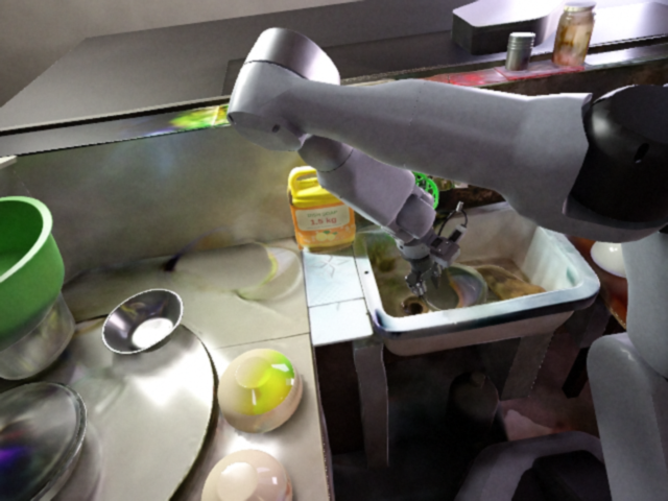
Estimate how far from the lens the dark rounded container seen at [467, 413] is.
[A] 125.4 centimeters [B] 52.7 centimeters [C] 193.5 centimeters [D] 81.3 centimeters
A
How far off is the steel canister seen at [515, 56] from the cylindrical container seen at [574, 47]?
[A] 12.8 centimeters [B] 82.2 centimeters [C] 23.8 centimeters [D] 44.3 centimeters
A
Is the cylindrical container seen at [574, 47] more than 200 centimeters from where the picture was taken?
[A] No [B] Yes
A
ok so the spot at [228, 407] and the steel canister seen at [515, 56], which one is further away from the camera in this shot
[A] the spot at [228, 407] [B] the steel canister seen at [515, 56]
B
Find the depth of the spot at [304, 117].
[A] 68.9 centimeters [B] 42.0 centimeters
B
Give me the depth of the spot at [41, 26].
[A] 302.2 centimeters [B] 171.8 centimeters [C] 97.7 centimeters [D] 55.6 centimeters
B
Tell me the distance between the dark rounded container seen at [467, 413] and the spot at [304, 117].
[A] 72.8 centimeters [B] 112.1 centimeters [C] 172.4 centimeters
B
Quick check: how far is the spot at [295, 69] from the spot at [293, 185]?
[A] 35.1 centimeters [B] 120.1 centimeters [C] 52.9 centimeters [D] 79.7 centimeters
C
